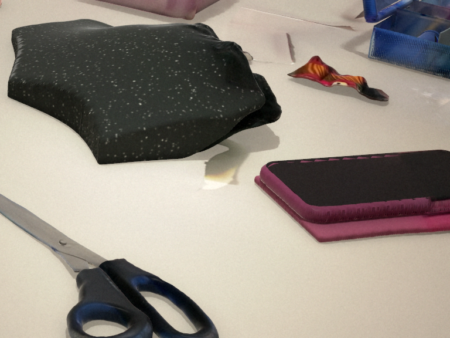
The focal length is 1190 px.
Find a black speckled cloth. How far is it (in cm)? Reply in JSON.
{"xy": [158, 87], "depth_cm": 82.1}
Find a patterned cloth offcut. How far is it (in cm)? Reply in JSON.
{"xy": [324, 75], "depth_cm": 96.1}
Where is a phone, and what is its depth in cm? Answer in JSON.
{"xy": [409, 190], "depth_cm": 75.7}
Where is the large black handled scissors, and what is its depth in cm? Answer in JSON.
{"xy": [127, 305], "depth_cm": 61.0}
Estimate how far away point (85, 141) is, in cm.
81.6
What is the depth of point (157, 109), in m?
0.803
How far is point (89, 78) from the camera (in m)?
0.842
